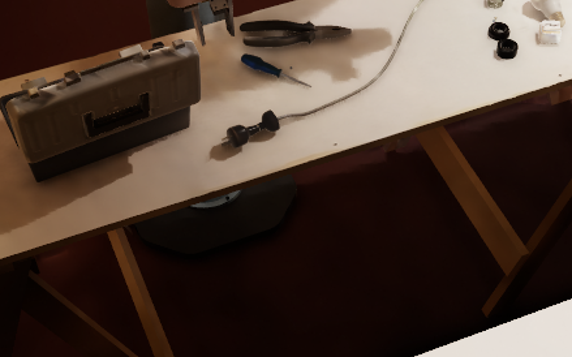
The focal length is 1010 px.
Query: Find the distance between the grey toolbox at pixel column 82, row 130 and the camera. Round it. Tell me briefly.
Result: Close to 1.6 m.
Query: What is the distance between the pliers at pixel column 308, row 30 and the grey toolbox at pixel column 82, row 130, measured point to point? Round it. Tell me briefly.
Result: My estimate is 0.5 m.
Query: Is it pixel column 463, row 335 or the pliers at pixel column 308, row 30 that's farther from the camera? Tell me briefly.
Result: Pixel column 463, row 335.
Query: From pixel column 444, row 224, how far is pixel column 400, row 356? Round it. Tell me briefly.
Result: It comes to 0.4 m.
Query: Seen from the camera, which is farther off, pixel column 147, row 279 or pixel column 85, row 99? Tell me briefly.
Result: It's pixel column 147, row 279.
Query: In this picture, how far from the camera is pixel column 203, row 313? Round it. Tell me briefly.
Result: 2.5 m, roughly.
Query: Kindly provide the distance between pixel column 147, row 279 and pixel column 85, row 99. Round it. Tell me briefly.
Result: They're about 1.1 m apart.
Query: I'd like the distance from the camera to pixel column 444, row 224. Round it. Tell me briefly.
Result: Pixel column 444, row 224 sits about 2.7 m away.
